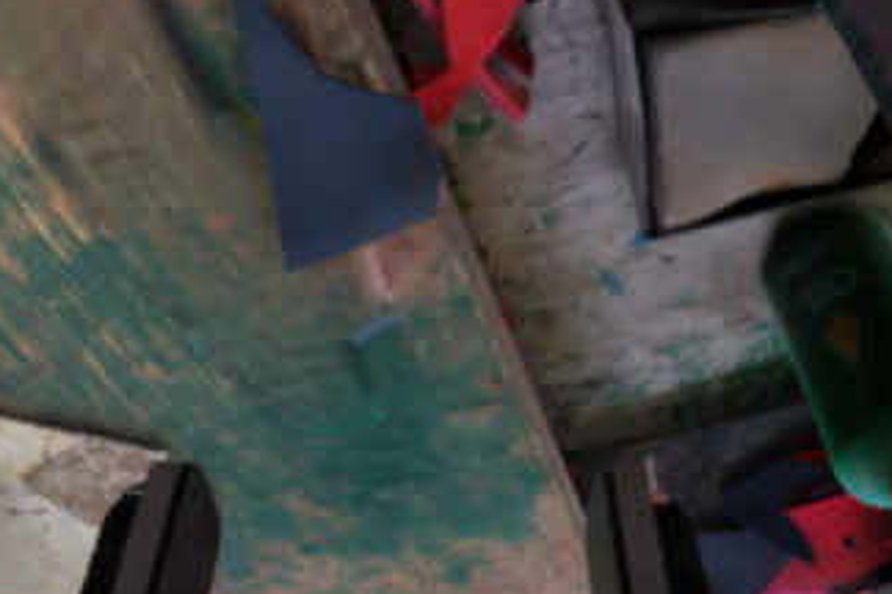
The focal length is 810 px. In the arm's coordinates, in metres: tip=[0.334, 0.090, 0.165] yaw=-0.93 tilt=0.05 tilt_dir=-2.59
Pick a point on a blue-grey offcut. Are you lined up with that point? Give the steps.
Blue-grey offcut: at (338, 178)
Going straight down, the gripper lands at: (415, 222)
Gap right in the image ≈ -0.017 m
Gap up in the image ≈ 0.011 m
Image right, in the arm's axes = (cos(yaw), sin(yaw)) = (cos(-0.93), sin(-0.93)) = (0.598, -0.802)
Image up, in the arm's axes = (-sin(yaw), cos(yaw)) = (0.802, 0.598)
Move = gap right * image right + gap up * image up = -0.017 * (0.598, -0.802) + 0.011 * (0.802, 0.598) = (-0.001, 0.020) m
Target = tip + move = (0.334, 0.090) + (-0.001, 0.020) = (0.333, 0.110) m
Distance to move = sqrt((-0.001)^2 + 0.020^2) = 0.02002 m
Lined up (within 0.02 m)? 0.02002 >= 0.02, so no
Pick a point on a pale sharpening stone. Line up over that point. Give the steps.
Pale sharpening stone: at (774, 125)
Going straight down, the gripper lands at: (415, 222)
Gap right in the image ≈ 0.089 m
Gap up in the image ≈ 0.009 m
Image right, in the arm's axes = (cos(yaw), sin(yaw)) = (cos(-0.93), sin(-0.93)) = (0.598, -0.802)
Image up, in the arm's axes = (-sin(yaw), cos(yaw)) = (0.802, 0.598)
Move = gap right * image right + gap up * image up = 0.089 * (0.598, -0.802) + 0.009 * (0.802, 0.598) = (0.060, -0.066) m
Target = tip + move = (0.334, 0.090) + (0.060, -0.066) = (0.394, 0.024) m
Distance to move = sqrt(0.060^2 + (-0.066)^2) = 0.089 m
Lined up before moving (within 0.02 m)? 0.089 >= 0.02, so no
